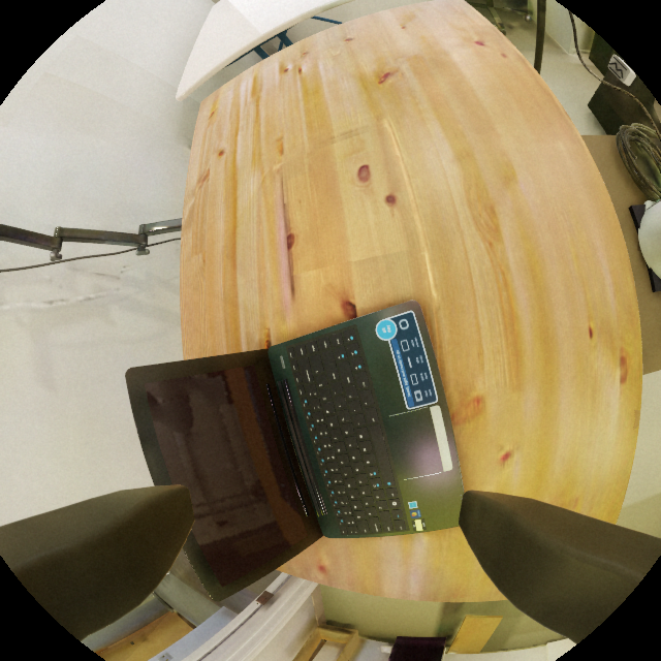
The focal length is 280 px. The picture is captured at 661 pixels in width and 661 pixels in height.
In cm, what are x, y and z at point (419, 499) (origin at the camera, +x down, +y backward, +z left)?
(20.7, -28.2, -11.0)

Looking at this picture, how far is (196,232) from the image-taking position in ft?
1.577

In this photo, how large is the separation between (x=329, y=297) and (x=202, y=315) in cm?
25.5

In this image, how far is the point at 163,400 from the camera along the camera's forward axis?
0.813ft

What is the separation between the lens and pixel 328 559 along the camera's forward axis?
13.85 inches

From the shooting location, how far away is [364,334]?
31.6 cm

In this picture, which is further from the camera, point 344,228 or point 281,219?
point 281,219

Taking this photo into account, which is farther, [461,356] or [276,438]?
[276,438]

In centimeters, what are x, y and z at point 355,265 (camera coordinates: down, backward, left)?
(-8.1, -34.0, -3.2)

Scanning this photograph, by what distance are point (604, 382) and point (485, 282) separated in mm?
198

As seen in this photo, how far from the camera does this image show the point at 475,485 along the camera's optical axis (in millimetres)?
269

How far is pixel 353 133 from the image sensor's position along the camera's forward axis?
34.1cm

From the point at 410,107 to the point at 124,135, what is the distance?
88.2 cm

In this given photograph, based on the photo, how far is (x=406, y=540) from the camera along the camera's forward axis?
11.85 inches

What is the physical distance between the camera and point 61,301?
17.13 inches

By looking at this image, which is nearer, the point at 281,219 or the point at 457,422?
the point at 457,422

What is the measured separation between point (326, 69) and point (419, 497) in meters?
0.722
